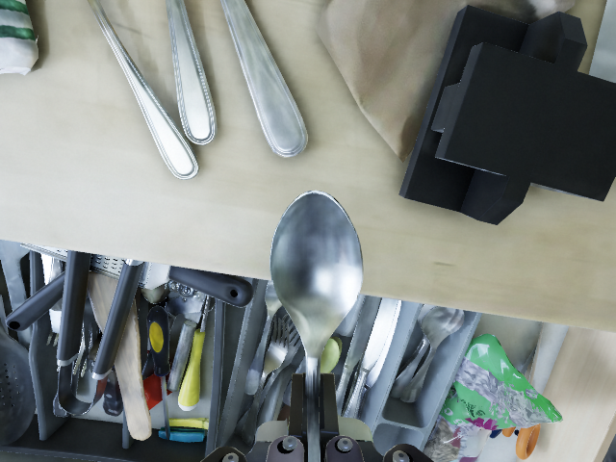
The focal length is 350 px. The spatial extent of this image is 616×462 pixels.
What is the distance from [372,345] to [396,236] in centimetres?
25.1

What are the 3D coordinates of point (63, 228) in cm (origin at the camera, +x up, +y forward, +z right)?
(0.2, 22.1, -15.4)

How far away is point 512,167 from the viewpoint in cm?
16.4

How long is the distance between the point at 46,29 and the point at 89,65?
0.090 ft

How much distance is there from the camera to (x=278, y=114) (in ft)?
0.637

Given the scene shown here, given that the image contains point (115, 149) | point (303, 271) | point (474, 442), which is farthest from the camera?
point (474, 442)

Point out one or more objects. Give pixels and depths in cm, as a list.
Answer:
- wooden spatula (141, 412): 40.4 cm
- black handled utensil (32, 307): 39.3 cm
- spoon (320, 233): 13.4 cm

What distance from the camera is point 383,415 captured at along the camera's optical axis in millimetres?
433

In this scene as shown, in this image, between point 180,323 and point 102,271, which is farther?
point 180,323

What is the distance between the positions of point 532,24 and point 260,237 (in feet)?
0.599

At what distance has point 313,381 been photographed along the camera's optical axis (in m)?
0.141

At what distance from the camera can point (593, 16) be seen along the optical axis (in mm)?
189

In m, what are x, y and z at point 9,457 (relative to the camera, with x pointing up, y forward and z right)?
(-0.288, 0.448, -0.380)

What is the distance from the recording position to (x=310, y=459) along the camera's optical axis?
6.32 inches

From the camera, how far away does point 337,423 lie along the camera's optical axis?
13.0cm

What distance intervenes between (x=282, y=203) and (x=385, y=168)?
65 mm

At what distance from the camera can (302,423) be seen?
0.130 m
